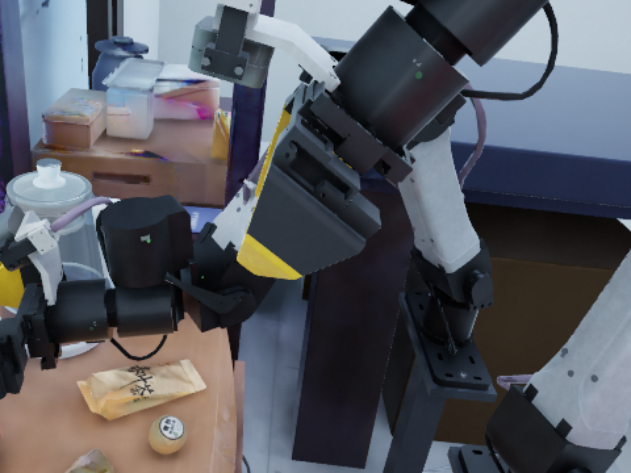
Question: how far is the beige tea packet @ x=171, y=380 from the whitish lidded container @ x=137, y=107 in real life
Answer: approximately 381 millimetres

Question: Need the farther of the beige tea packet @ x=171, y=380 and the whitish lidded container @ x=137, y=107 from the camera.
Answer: the whitish lidded container

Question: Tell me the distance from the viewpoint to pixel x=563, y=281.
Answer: approximately 1137 millimetres

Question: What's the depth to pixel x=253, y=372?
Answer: approximately 1397 millimetres

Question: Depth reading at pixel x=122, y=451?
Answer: approximately 596 millimetres

